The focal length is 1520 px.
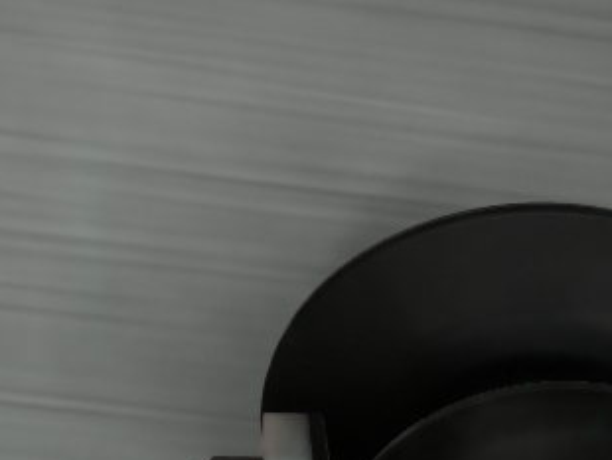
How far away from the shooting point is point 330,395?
166mm

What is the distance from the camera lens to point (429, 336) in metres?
0.160

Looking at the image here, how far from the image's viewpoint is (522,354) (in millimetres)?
158

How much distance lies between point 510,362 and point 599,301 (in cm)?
1.1

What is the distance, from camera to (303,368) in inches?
6.51

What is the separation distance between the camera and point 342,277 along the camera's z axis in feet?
0.524

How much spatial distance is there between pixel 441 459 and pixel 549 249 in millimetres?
26

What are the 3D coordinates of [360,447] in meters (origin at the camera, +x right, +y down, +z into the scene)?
(0.006, 0.024, 0.168)

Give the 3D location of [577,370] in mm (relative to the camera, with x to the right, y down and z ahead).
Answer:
(27, 14, 157)

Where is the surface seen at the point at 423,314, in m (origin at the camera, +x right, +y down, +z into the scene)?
(0.012, 0.009, 0.159)

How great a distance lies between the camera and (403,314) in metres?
0.159

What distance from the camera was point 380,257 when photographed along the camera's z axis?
0.518 feet

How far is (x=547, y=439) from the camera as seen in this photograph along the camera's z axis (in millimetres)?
142

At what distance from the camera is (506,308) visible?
15.8 centimetres

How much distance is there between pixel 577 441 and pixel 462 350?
0.79 inches
